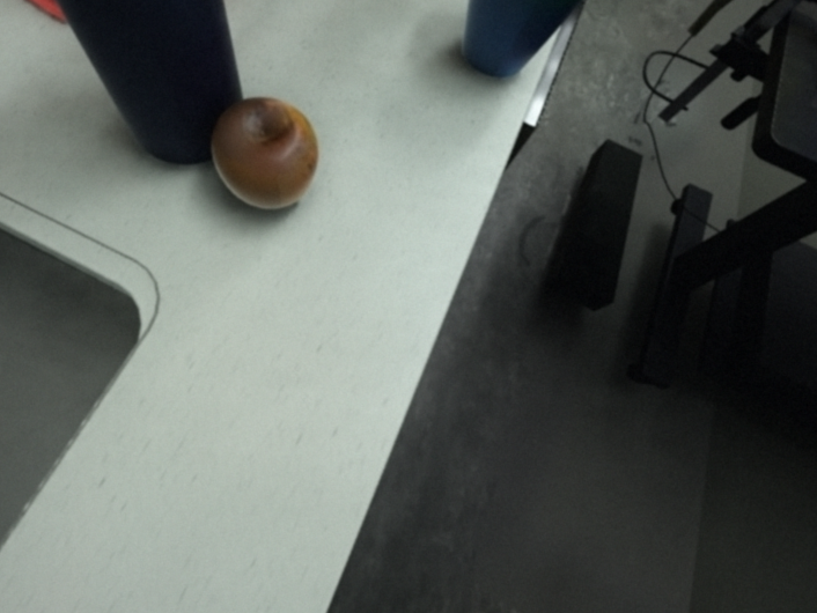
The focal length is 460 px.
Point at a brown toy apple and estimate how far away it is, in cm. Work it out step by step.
Position in the image: (252, 149)
Opposite edges: (265, 97), (265, 208)
Apparent size = 208 - 97 = 111 px
Actual size ~ 6.1 cm
Distance = focal length * actual size / apparent size = 460 * 6.1 / 111 = 25.3 cm
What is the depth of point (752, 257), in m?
0.94
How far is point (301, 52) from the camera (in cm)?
33.9
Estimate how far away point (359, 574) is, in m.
0.95
